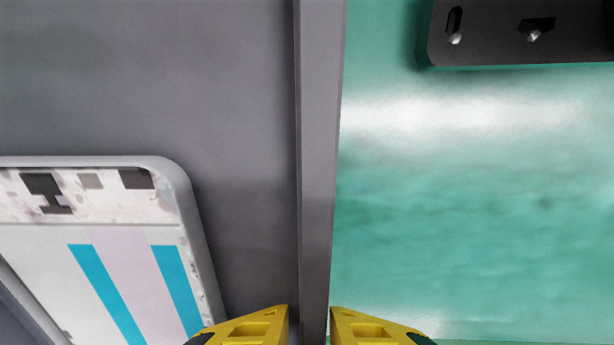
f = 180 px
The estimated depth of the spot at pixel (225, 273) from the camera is 7.3 cm.
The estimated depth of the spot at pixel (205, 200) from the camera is 6.1 cm.
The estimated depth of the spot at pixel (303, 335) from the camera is 6.9 cm.
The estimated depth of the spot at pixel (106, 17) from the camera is 4.3 cm.
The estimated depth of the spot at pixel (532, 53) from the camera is 8.0 cm.
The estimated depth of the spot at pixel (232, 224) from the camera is 6.4 cm.
